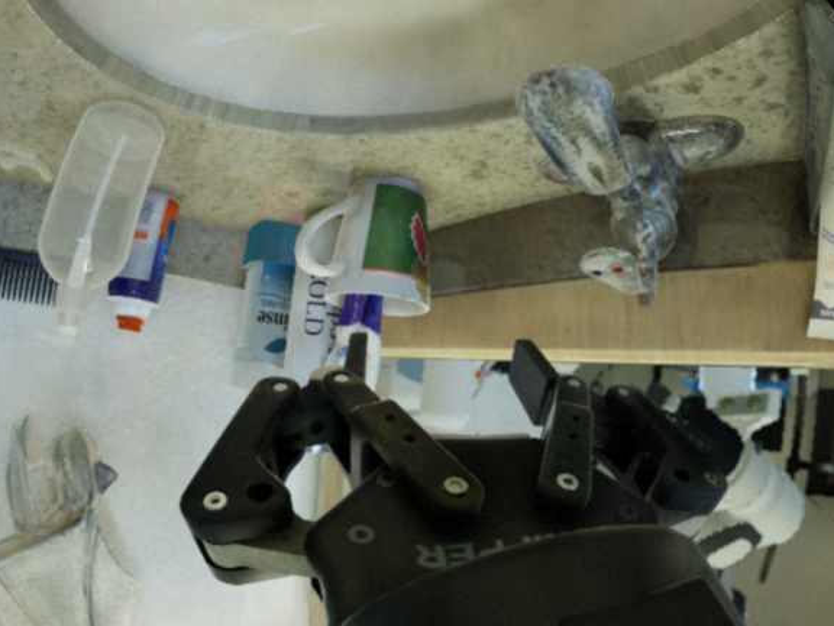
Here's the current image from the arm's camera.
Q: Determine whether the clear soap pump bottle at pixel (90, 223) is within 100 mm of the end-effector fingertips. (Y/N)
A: N.
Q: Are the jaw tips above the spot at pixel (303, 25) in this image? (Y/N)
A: N.
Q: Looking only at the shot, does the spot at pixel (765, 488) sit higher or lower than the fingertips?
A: Lower.
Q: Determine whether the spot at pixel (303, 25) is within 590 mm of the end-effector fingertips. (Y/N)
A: Y.
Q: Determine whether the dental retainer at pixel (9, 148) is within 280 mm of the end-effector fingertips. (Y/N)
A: N.
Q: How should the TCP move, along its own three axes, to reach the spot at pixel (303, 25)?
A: 89 mm left, 213 mm up, 171 mm forward.
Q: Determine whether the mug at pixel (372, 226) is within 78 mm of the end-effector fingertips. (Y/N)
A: N.
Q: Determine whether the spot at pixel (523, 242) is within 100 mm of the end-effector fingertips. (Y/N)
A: N.
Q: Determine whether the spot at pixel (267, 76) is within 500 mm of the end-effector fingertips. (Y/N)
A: Y.
